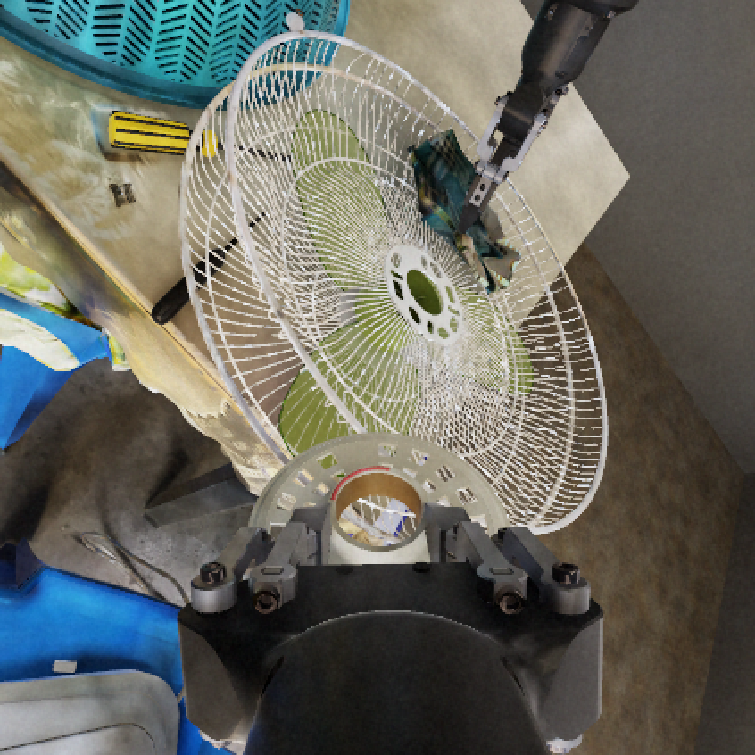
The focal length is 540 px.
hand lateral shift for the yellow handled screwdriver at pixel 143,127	Left 176 millimeters.
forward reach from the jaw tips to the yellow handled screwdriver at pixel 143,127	201 millimeters.
